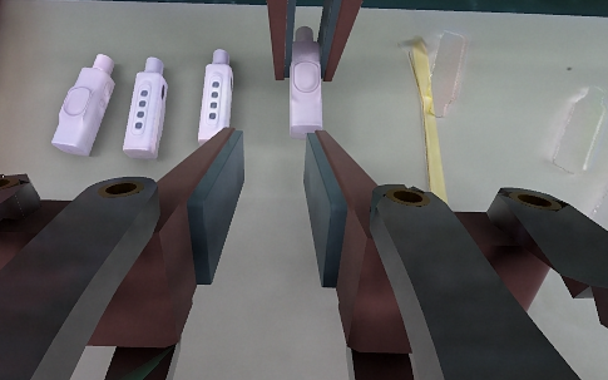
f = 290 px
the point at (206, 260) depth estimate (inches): 2.2
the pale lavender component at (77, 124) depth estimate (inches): 5.4
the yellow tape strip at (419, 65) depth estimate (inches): 7.2
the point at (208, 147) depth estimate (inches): 3.1
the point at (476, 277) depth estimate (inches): 1.1
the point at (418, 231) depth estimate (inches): 1.4
